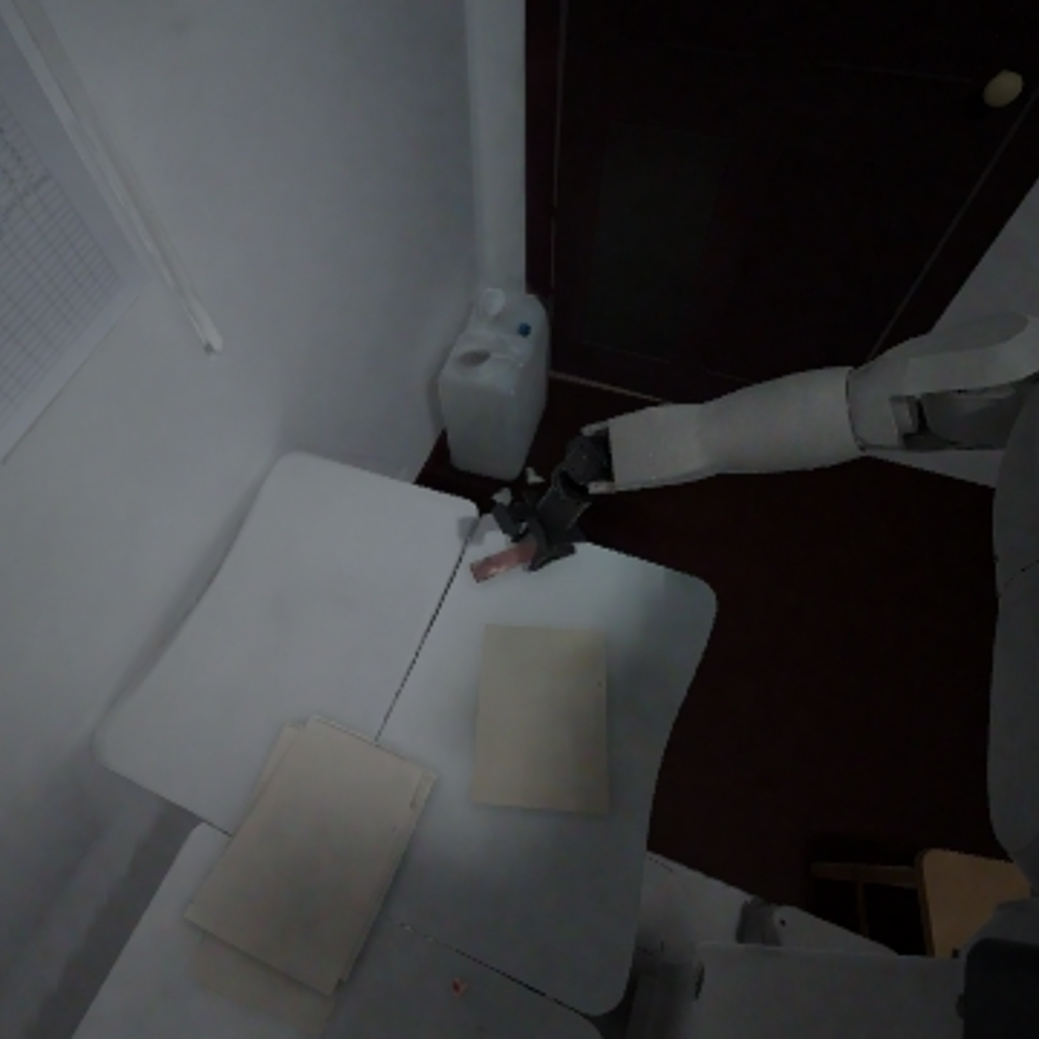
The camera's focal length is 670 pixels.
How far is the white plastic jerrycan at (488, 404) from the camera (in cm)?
185.5
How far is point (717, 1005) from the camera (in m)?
0.478
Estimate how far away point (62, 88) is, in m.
0.667
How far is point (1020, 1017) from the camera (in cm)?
16.5
